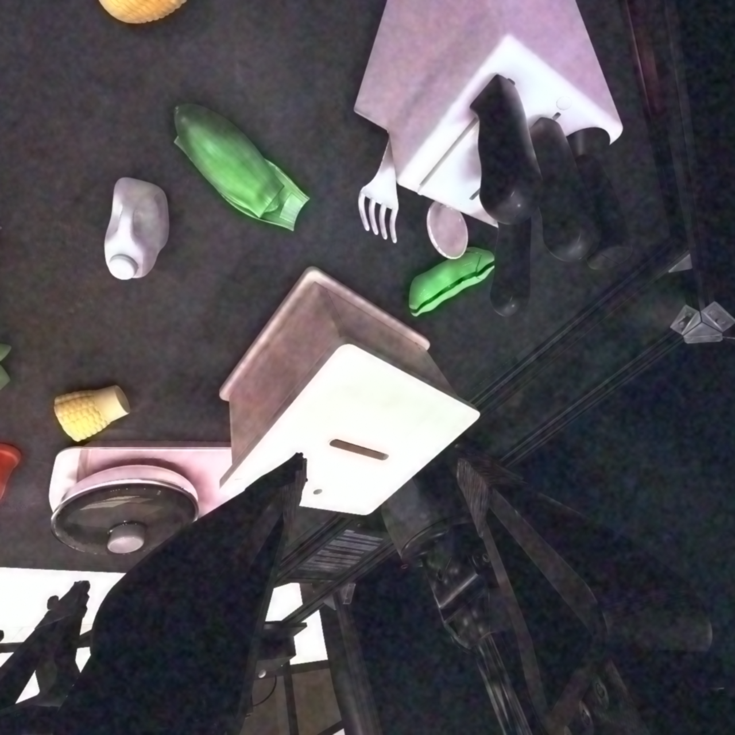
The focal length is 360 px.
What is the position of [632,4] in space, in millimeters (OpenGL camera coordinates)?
(173, 237, -236)

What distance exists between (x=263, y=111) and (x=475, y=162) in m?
0.140

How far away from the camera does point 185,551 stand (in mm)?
83

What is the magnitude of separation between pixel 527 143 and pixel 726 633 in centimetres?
55.5

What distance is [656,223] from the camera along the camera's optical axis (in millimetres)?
373

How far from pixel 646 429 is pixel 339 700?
0.751 metres

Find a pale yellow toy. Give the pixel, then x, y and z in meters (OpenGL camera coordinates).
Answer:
[111,404], at (-0.199, -0.029, -0.281)

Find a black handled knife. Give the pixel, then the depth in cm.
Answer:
[509, 193], 10.6 cm

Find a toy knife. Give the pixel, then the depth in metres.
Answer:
[508, 250], 0.173 metres

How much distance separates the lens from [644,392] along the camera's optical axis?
530 mm

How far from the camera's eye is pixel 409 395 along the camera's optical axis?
251 millimetres

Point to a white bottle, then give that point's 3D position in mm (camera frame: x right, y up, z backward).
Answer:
(139, 231), at (-122, 73, -194)

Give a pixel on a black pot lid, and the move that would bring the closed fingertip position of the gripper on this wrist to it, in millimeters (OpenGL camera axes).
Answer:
(111, 511), offset (-234, -93, -177)

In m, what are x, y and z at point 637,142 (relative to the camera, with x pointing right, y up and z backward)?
(0.228, 0.190, -0.306)

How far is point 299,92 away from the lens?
0.216m

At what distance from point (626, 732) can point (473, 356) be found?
36.7 cm

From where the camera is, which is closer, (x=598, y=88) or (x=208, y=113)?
(x=598, y=88)

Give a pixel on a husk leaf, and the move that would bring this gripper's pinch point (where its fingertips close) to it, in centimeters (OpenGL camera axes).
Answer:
(223, 154), offset (-8.7, 15.8, -6.0)

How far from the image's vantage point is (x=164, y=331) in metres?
0.283

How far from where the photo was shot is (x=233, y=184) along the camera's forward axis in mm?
216

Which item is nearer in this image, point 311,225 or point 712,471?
point 311,225

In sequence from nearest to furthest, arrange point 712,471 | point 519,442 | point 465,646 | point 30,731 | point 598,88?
point 598,88 → point 30,731 → point 465,646 → point 712,471 → point 519,442

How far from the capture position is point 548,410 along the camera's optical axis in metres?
0.548
